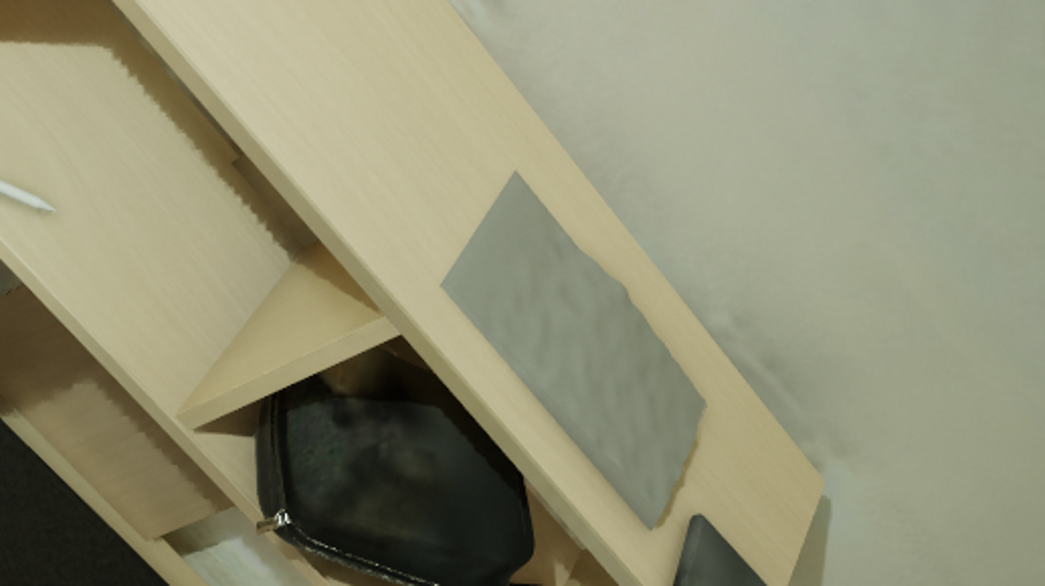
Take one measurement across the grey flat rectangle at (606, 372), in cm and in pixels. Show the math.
Actual size ≈ 24.6 cm
Edge pixels: (479, 224), (683, 462)
Size in the image = √((683 - 479)² + (462 - 224)²) = 313 px
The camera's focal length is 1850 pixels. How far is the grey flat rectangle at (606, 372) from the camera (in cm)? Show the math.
Depth = focal length · actual size / size in the image = 1850 · 24.6 / 313 = 145.4 cm
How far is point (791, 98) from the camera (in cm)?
141.8
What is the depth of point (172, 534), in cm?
204.6
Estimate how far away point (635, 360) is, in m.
1.43
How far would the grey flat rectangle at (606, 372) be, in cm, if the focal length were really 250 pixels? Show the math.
Depth = focal length · actual size / size in the image = 250 · 24.6 / 313 = 19.6 cm
